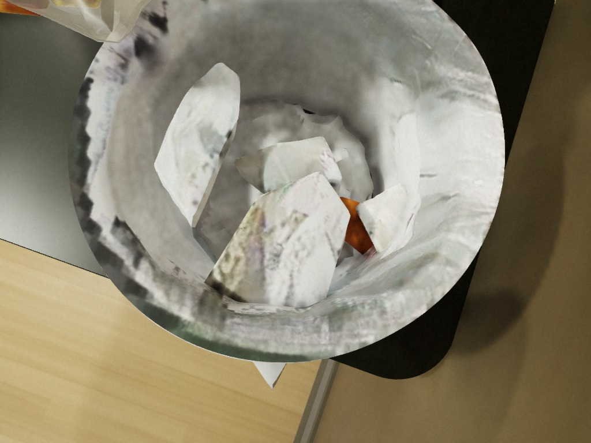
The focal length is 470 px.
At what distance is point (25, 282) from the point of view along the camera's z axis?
122.5 cm

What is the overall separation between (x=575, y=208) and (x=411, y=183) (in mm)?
165

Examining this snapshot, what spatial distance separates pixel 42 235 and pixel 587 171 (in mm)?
589

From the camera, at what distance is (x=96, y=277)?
4.066 feet

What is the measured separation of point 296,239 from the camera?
353 mm

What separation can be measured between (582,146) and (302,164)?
0.29 meters

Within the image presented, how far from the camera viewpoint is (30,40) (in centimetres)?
59.6

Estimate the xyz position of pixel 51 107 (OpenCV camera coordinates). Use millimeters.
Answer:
(-303, -142, 586)

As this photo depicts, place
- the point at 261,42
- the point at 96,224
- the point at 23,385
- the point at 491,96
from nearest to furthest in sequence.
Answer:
1. the point at 96,224
2. the point at 491,96
3. the point at 261,42
4. the point at 23,385

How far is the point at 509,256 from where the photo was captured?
1.707 feet

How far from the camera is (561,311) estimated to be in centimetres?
39.9

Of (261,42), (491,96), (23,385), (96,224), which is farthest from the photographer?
(23,385)

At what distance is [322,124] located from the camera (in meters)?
0.45

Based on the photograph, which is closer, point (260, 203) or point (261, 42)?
point (260, 203)

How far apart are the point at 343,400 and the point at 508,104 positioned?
2.197ft

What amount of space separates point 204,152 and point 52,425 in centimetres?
115.3

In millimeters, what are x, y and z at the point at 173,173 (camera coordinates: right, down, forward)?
(-85, -34, 331)

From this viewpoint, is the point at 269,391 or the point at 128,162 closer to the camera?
the point at 128,162

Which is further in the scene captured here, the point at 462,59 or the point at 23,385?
the point at 23,385

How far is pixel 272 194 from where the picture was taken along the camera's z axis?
1.180 ft

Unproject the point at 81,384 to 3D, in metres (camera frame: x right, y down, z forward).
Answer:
(-0.544, 0.414, 1.201)

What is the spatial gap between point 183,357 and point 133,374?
5.15 inches

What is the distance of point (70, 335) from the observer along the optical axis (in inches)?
47.85
